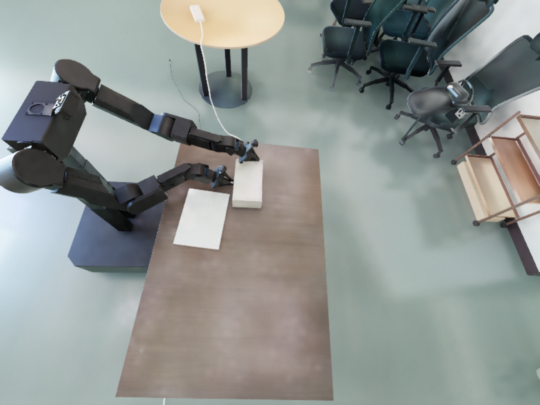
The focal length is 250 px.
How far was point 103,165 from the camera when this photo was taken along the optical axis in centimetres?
209.5

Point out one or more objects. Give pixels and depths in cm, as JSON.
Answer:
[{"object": "thin rectangular slab", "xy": [195, 219], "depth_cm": 119.0}, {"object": "white drawer box", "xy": [247, 186], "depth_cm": 122.5}]

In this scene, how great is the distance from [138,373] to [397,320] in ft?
5.566

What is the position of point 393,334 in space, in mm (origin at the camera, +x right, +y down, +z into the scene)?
(882, 943, 1757)

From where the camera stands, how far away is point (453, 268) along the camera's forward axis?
79.92 inches

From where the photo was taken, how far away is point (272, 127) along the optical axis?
2.488 m

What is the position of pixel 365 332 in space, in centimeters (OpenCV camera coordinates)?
(67.6, 92.0, 174.3)

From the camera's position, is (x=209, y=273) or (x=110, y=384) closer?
(x=209, y=273)

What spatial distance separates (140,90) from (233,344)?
8.489ft

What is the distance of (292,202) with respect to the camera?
1.293 m

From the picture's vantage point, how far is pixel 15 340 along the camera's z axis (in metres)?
1.508

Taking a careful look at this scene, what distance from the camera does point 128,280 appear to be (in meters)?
1.725

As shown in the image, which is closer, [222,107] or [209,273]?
[209,273]

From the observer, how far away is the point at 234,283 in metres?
1.083

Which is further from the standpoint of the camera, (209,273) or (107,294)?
(107,294)

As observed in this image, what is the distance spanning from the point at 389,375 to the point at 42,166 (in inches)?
84.58

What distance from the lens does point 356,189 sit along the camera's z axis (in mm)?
2269

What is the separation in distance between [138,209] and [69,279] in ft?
3.724
